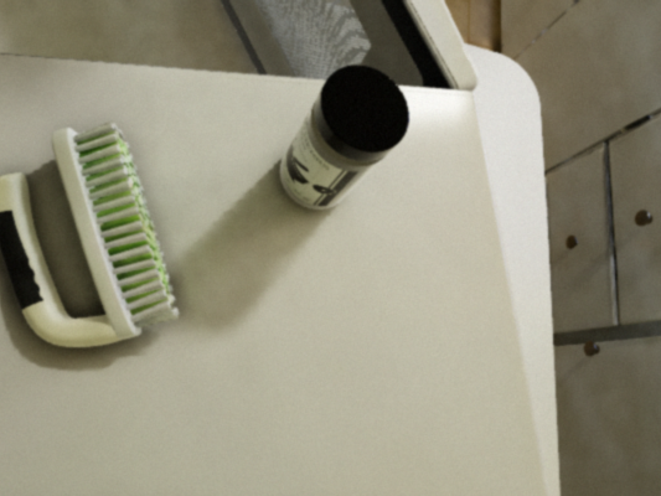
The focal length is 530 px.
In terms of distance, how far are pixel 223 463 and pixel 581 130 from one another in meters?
1.293

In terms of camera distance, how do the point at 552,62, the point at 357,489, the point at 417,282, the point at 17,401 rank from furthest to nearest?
the point at 552,62, the point at 417,282, the point at 357,489, the point at 17,401

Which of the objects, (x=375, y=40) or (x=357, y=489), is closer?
(x=357, y=489)

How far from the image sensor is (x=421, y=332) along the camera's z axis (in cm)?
31.9

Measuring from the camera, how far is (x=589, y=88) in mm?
1293

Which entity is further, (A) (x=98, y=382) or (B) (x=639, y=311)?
(B) (x=639, y=311)

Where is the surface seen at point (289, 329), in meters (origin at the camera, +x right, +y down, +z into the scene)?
(-0.022, 0.045, 0.296)

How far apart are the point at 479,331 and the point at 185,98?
0.225 m

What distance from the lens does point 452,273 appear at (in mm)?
336

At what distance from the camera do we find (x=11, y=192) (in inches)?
10.20

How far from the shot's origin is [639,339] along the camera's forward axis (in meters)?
1.038

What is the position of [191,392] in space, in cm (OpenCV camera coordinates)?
(-7.0, 7.3, 27.3)

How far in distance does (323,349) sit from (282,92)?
15.8 cm

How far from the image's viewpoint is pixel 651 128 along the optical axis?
3.578 ft

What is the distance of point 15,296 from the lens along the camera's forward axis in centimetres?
25.5

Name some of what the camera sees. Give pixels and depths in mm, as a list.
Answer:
- small jar (315,182): 283 mm
- brush (87,156): 256 mm

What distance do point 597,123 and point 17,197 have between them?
1291 millimetres

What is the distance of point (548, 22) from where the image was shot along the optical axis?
1501 millimetres
